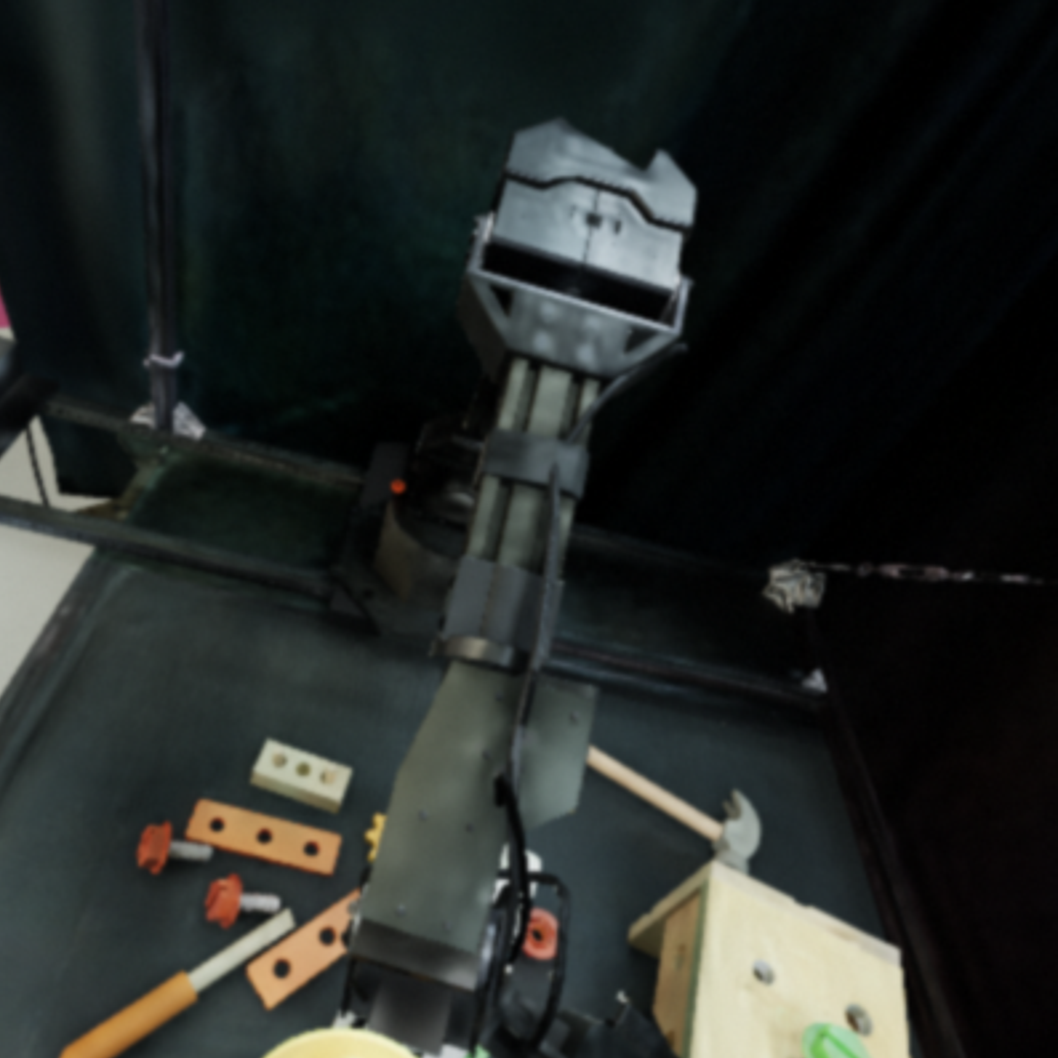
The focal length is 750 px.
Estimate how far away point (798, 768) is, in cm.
71.5
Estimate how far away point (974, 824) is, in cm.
58.9
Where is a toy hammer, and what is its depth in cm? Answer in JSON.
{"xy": [736, 846], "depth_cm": 61.5}
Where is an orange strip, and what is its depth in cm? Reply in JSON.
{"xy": [241, 840], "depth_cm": 54.4}
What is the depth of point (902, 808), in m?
0.665
